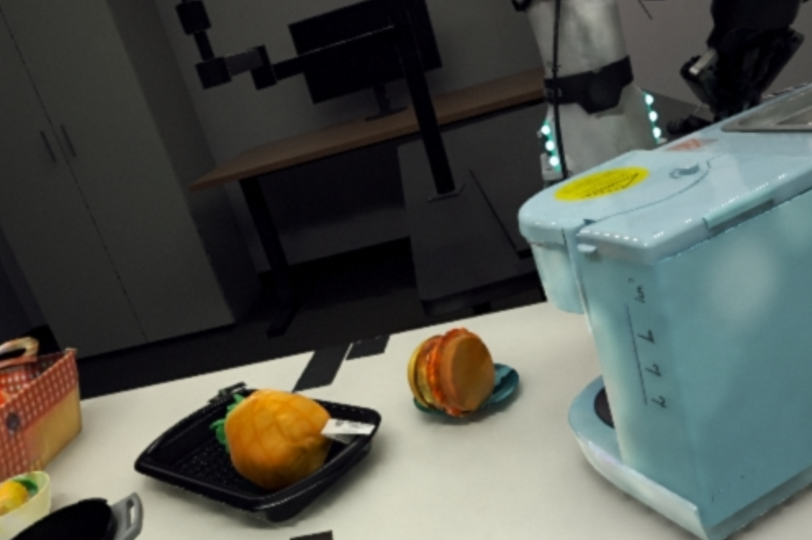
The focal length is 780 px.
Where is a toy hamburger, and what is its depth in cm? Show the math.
Location: (434, 378)
Edge pixels: (432, 335), (471, 413)
Size in pixels = √((471 − 432)² + (413 − 335)²) = 87 px
Real size ≈ 7.9 cm
Distance = focal length × real size ÷ size in pixels = 780 × 7.9 ÷ 87 = 70.8 cm
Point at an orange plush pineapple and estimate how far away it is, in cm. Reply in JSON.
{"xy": [264, 444], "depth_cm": 64.9}
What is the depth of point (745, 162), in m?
0.481
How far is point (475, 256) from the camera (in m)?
1.074
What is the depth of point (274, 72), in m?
1.177
